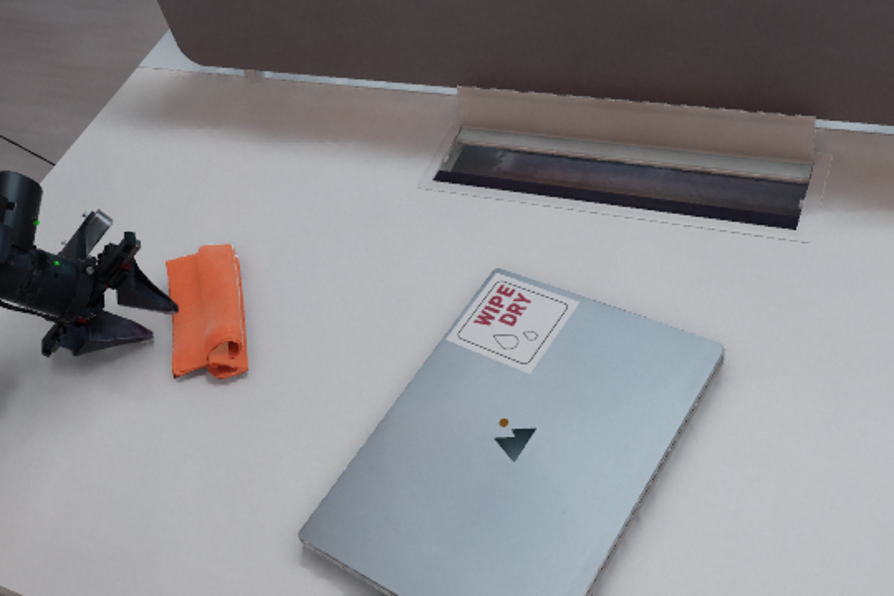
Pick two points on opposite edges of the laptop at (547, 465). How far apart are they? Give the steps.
Real span ~ 22.8 cm
Opposite edges: (407, 385), (635, 516)
Span in pixels = sqrt((635 - 407)**2 + (516 - 385)**2) = 263 px
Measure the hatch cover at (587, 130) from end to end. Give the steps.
Real span ~ 36.4 cm
Opposite edges: (461, 120), (812, 150)
Span in pixels = sqrt((812 - 461)**2 + (150 - 120)**2) = 352 px
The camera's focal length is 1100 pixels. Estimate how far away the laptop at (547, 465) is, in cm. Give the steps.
Depth = focal length * real span / span in pixels = 1100 * 22.8 / 263 = 95.4 cm
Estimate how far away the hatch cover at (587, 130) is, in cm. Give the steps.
Depth = focal length * real span / span in pixels = 1100 * 36.4 / 352 = 113.8 cm
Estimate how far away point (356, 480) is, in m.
0.929
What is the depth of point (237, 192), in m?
1.280
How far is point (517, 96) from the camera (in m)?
1.189
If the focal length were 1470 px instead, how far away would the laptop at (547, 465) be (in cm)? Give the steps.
Depth = focal length * real span / span in pixels = 1470 * 22.8 / 263 = 127.4 cm
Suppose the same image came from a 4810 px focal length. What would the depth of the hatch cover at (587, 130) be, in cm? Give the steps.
Depth = focal length * real span / span in pixels = 4810 * 36.4 / 352 = 497.4 cm
